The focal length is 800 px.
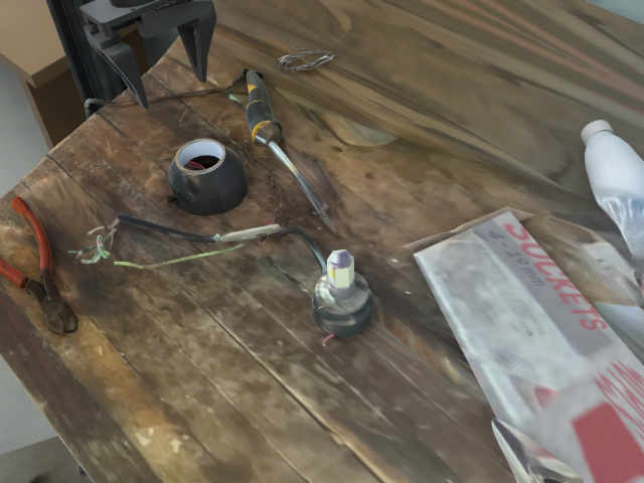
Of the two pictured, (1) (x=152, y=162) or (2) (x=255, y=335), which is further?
(1) (x=152, y=162)

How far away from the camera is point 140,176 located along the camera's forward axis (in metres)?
0.875

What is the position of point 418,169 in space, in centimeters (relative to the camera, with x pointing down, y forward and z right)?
(-7.7, 85.9, 10.2)

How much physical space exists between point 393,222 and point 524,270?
0.141 meters

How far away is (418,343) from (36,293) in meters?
0.366

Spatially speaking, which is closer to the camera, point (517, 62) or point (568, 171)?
point (568, 171)

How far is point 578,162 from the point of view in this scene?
853 mm

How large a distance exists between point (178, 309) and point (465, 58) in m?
0.472

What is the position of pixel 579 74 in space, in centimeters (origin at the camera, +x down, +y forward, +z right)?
(-19.3, 94.3, 29.8)

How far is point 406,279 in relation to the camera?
2.516ft

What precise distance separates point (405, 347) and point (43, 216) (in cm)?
40.8

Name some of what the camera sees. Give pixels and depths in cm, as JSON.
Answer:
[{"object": "dark cable", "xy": [232, 85], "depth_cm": 96.0}, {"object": "orange handled pliers", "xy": [59, 309], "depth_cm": 75.5}, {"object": "led headlight bulb", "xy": [339, 280], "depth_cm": 69.3}, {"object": "black tape roll", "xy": [221, 190], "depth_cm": 81.5}, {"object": "white cardboard socket box", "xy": [515, 298], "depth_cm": 72.5}]

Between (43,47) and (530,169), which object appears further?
(43,47)

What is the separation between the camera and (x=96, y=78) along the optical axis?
1.465 meters

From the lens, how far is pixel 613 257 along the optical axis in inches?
30.37

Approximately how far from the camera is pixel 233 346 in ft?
2.388

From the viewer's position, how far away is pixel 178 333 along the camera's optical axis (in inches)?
29.14

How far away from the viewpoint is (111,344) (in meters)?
0.736
